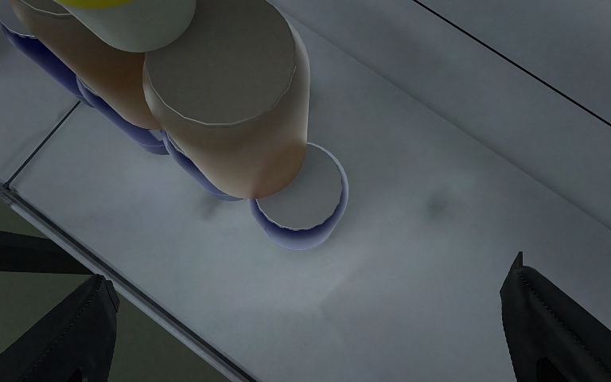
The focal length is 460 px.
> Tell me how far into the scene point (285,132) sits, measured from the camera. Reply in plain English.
From the viewpoint of this photo, point (285,132) is 17.6 cm away.
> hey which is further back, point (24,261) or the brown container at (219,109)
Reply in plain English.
When point (24,261) and the brown container at (219,109) are compared by camera distance, the farther is point (24,261).
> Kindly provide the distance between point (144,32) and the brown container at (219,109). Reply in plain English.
Measured point to point, point (144,32) and the brown container at (219,109) are 3.4 cm apart.
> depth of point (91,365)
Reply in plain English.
The depth of point (91,365) is 9.5 cm.
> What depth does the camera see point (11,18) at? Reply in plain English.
Along the camera's viewing axis, point (11,18) is 29.4 cm out.
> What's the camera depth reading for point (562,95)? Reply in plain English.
The depth of point (562,95) is 29.5 cm.
